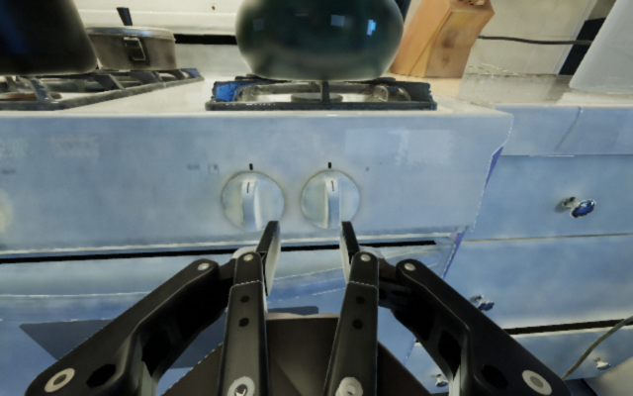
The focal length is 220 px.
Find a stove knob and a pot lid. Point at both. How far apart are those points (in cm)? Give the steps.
Stove knob: at (331, 208), depth ≈ 19.6 cm
Pot lid: at (142, 30), depth ≈ 42.7 cm
Difference in the image plane ≈ 47.6 cm
Depth difference = 42.7 - 19.6 = 23.1 cm
Straight-line distance = √(difference in the image plane² + depth difference²) = √(47.6² + 23.1²) = 52.9 cm
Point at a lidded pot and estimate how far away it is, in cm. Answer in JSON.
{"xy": [149, 55], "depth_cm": 45.0}
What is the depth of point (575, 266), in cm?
42.6
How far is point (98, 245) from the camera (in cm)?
22.2
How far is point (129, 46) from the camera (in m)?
0.353
